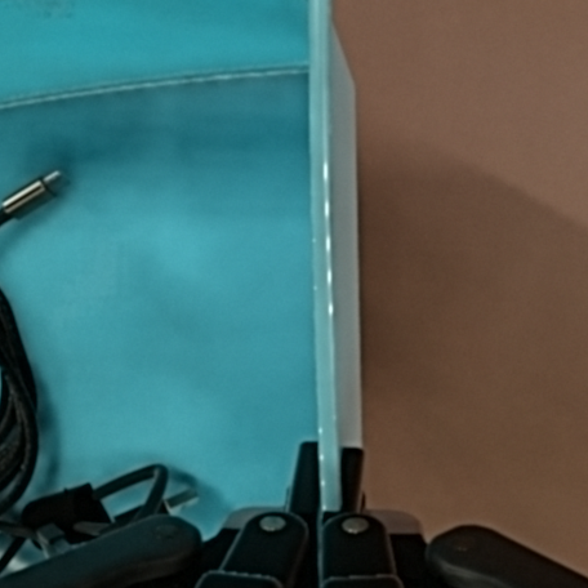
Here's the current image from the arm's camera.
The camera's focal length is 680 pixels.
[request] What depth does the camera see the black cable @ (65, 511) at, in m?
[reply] 0.246 meters
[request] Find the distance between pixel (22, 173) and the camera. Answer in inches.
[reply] 9.5 inches
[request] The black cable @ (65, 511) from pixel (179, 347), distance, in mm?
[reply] 82 millimeters
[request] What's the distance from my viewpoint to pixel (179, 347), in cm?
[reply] 23.4 centimeters
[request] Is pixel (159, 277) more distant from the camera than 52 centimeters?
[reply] no
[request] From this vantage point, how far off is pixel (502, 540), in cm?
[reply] 10.6 centimeters
